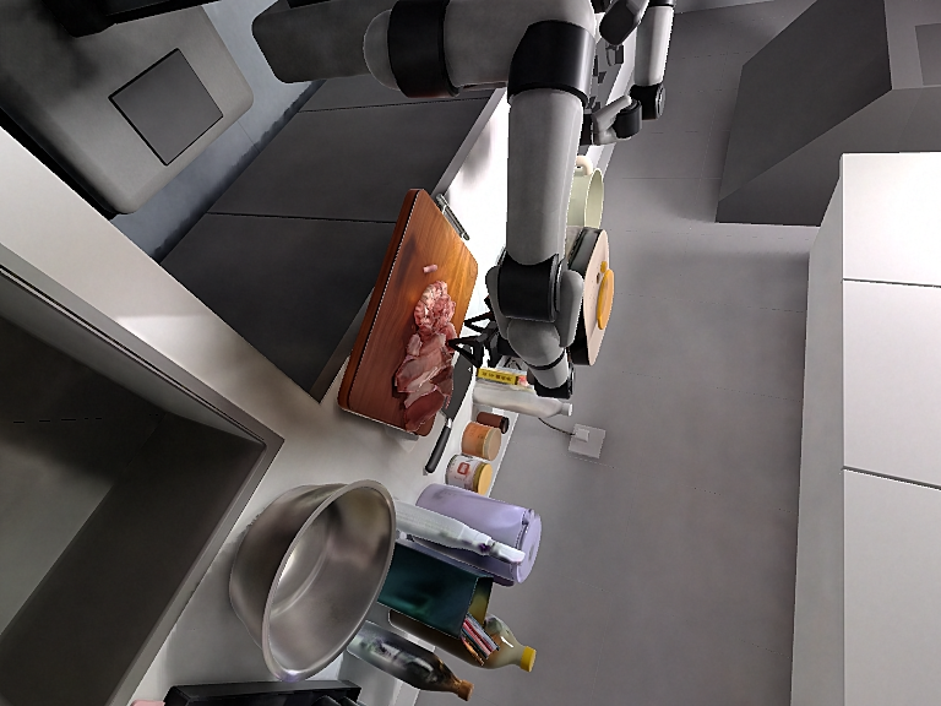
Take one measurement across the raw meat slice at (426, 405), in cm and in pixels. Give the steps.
Physical size ≈ 8.9 cm
Opposite edges: (405, 424), (441, 393)
Size in pixels = √((441 − 405)² + (424 − 393)²) = 48 px
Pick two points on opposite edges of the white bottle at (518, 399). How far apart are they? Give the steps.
Physical size ≈ 22.7 cm
Opposite edges: (473, 390), (562, 409)
Size in pixels = √((562 − 473)² + (409 − 390)²) = 91 px
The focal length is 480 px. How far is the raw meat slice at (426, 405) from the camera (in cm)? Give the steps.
Depth = focal length × physical size ÷ size in pixels = 480 × 8.9 ÷ 48 = 89.0 cm
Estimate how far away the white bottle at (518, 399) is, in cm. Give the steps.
Depth = focal length × physical size ÷ size in pixels = 480 × 22.7 ÷ 91 = 119.7 cm
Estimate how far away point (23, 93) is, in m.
0.804
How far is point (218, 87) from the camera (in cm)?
109.9
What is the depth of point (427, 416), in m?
0.911
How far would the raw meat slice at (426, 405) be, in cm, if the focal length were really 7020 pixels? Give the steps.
Depth = focal length × physical size ÷ size in pixels = 7020 × 8.9 ÷ 48 = 1301.6 cm
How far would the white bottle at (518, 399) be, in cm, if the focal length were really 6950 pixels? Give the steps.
Depth = focal length × physical size ÷ size in pixels = 6950 × 22.7 ÷ 91 = 1733.7 cm
